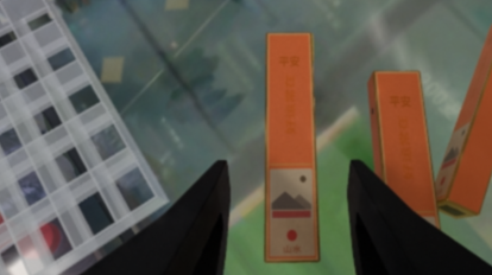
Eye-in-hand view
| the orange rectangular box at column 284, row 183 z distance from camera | 13 centimeters |
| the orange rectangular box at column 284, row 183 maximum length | 8 centimeters |
